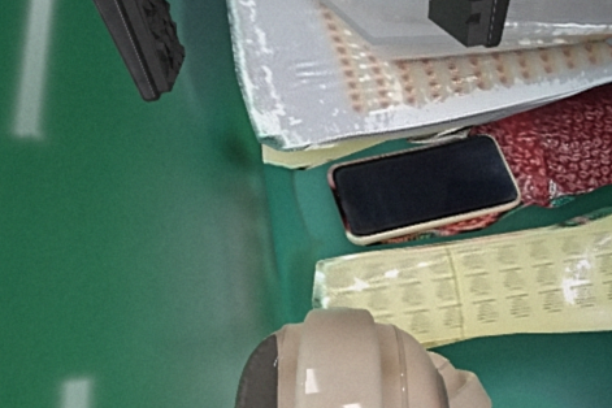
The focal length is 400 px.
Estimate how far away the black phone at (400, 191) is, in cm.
38.0
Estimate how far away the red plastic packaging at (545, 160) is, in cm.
42.0
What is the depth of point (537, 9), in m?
0.390
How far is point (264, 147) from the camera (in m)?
0.403
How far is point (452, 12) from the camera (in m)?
0.083
